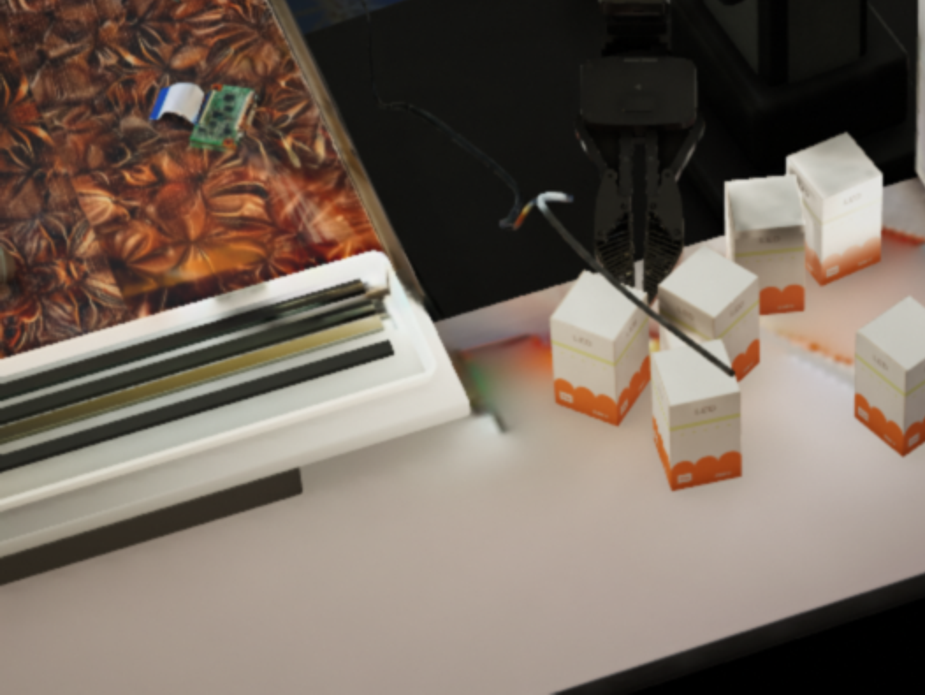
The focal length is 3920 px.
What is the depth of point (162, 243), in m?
2.743
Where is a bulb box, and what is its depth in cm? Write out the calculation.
Pixel: (899, 336)
Opposite edges: (901, 455), (909, 295)
Apparent size = sqrt((909 - 901)**2 + (455 - 295)**2) = 160 px
True size ~ 10.9 cm
Distance = focal length * true size / apparent size = 3920 * 10.9 / 160 = 267.1 cm
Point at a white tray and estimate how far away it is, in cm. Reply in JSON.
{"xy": [166, 438], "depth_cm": 261.8}
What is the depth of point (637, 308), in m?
2.621
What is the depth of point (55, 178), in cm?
278.9
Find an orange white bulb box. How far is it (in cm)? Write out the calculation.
Pixel: (843, 199)
Opposite edges: (827, 140), (854, 272)
Apparent size = sqrt((854 - 827)**2 + (272 - 140)**2) = 135 px
True size ~ 9.9 cm
Distance = focal length * true size / apparent size = 3920 * 9.9 / 135 = 287.5 cm
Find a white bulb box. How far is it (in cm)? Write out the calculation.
Pixel: (781, 271)
Opposite edges: (763, 177), (768, 314)
Apparent size = sqrt((768 - 763)**2 + (314 - 177)**2) = 137 px
True size ~ 9.9 cm
Distance = focal length * true size / apparent size = 3920 * 9.9 / 137 = 283.3 cm
